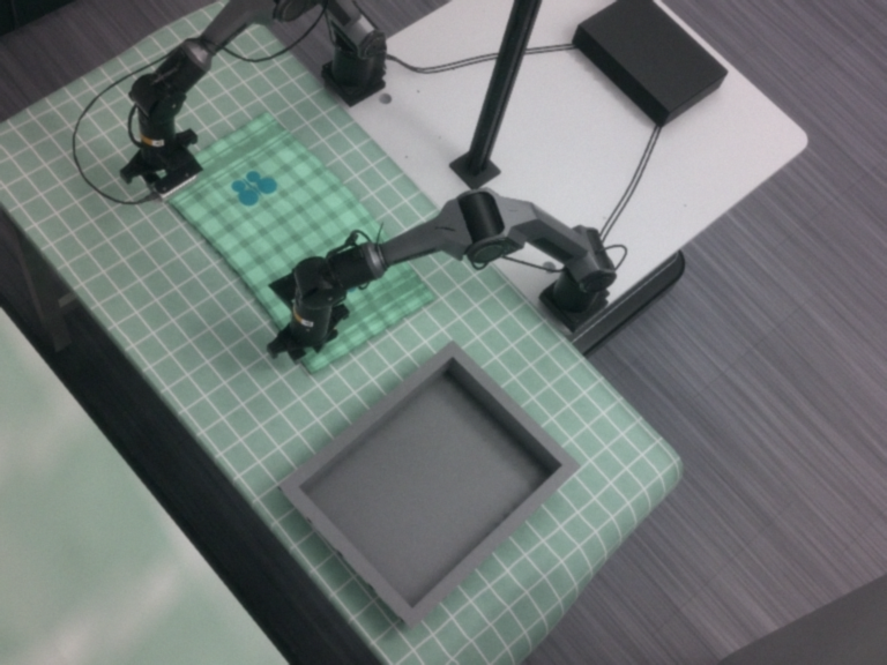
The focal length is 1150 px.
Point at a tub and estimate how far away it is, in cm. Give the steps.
Position in the image: (475, 467)
Endpoints: (344, 558), (513, 400)
Size in pixels = √((513 − 344)² + (558 − 400)²) = 231 px
Physical size ≈ 37.8 cm
Depth = focal length × physical size ÷ size in pixels = 1150 × 37.8 ÷ 231 = 188.2 cm
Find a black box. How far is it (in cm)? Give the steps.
Position in the image: (635, 42)
Endpoints: (601, 9), (697, 102)
Size in pixels = √((697 − 601)² + (102 − 9)²) = 134 px
Physical size ≈ 26.7 cm
Depth = focal length × physical size ÷ size in pixels = 1150 × 26.7 ÷ 134 = 229.1 cm
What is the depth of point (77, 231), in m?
1.941
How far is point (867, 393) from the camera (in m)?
2.921
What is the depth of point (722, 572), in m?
2.646
